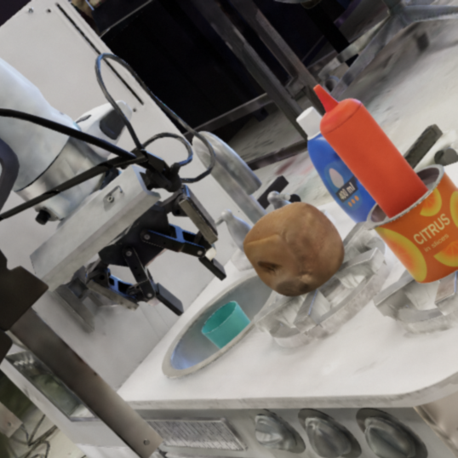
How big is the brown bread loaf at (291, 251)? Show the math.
Actual span ~ 8.0 cm
Endpoints: (257, 273), (334, 224)
Apparent span = sqrt((334 - 257)**2 + (273 - 224)**2) = 91 px
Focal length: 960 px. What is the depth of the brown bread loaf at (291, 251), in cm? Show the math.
Distance from the camera = focal length * actual span / apparent span = 960 * 8.0 / 91 = 84.4 cm
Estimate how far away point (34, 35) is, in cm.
109.7
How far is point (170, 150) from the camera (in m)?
1.163
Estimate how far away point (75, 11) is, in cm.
112.5
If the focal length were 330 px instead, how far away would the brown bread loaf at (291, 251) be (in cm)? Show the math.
Distance from the camera = focal length * actual span / apparent span = 330 * 8.0 / 91 = 29.0 cm
